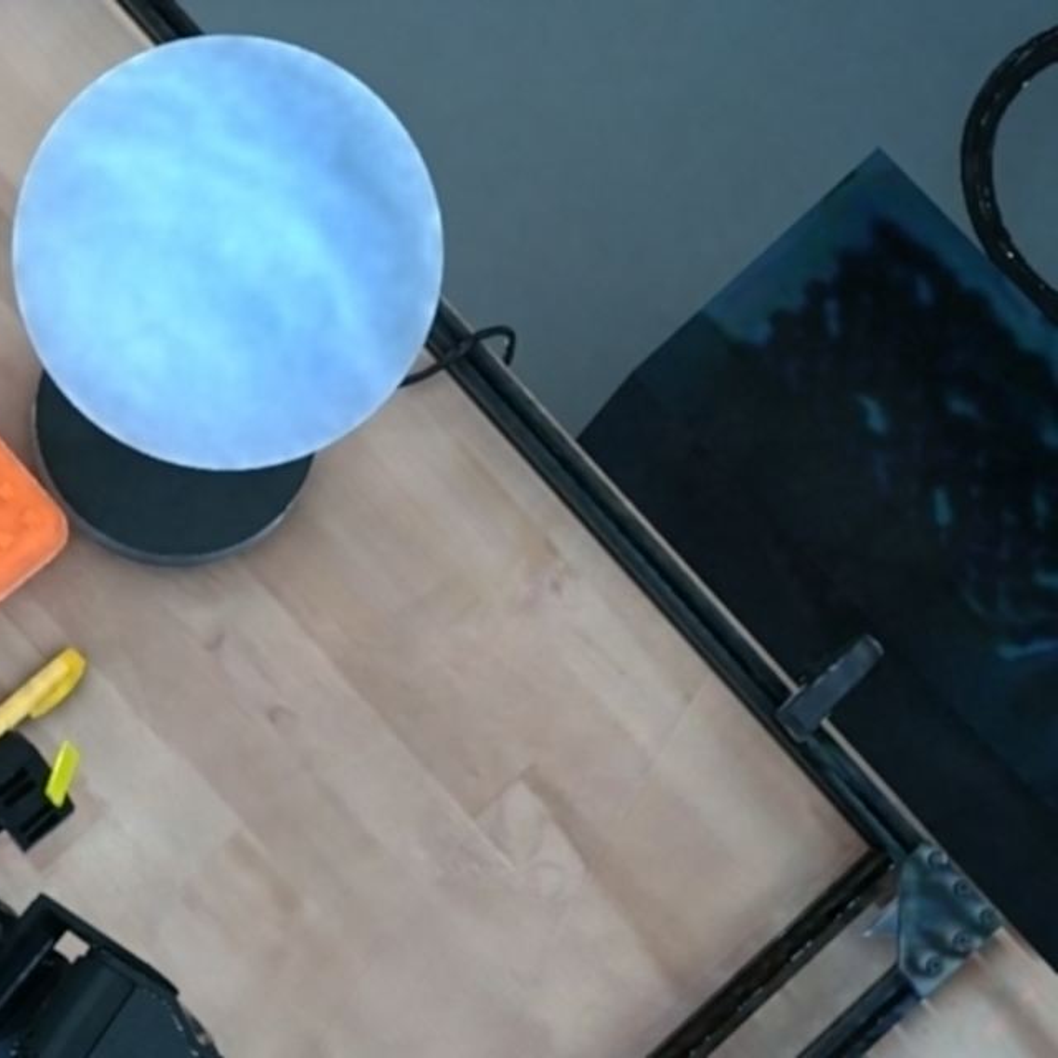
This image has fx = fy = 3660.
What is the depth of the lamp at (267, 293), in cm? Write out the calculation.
Real span ≈ 18.8 cm
Edge pixels: (25, 320), (441, 274)
Span in pixels = √((441 − 25)² + (320 − 274)²) = 419 px
Distance = focal length × real span ÷ span in pixels = 3660 × 18.8 ÷ 419 = 164.2 cm
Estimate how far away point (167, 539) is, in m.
1.929
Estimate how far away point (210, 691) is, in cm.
194.3
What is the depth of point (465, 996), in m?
1.920
